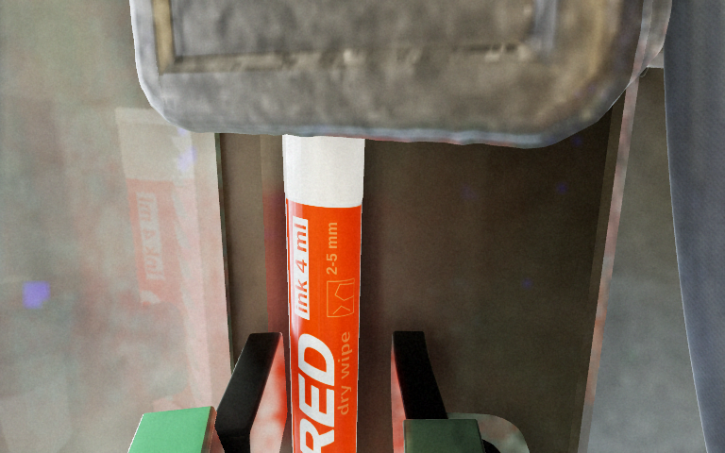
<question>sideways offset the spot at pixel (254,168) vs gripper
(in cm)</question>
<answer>1.8 centimetres to the left.</answer>
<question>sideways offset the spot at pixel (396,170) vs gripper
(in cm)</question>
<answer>1.2 centimetres to the right.</answer>
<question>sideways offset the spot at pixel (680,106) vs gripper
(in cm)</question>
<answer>14.1 centimetres to the right.</answer>
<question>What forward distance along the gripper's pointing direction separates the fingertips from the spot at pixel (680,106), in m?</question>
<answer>0.132 metres.</answer>
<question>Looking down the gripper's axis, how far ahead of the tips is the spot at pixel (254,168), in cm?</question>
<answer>0.8 centimetres.</answer>
